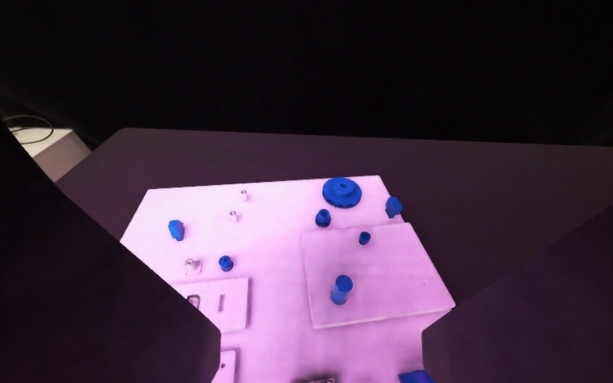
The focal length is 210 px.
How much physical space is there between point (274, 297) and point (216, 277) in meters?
0.07

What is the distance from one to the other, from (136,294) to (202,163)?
39.3cm

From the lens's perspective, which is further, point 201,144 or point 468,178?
point 201,144

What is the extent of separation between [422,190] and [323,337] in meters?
0.28

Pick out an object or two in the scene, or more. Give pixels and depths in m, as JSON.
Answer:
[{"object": "blue gear disc", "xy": [333, 195], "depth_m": 0.321}, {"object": "blue cylinder", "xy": [341, 286], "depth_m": 0.189}]

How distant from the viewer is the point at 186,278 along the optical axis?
0.779 ft

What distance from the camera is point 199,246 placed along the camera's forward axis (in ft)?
0.87

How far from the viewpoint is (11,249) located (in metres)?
0.02

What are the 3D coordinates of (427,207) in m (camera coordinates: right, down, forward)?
(0.194, 0.025, 0.333)

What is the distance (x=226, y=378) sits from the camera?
0.571 feet

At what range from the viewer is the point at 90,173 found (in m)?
0.36

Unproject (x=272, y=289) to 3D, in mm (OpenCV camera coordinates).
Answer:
(-38, 110, 233)

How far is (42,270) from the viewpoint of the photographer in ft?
0.08

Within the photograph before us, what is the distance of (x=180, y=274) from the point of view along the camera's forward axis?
0.24 m

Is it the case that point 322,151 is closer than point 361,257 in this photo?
No

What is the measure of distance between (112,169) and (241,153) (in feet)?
0.72

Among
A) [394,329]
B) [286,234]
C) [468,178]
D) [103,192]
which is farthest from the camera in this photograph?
[468,178]

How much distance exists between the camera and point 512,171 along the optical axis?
1.329 ft
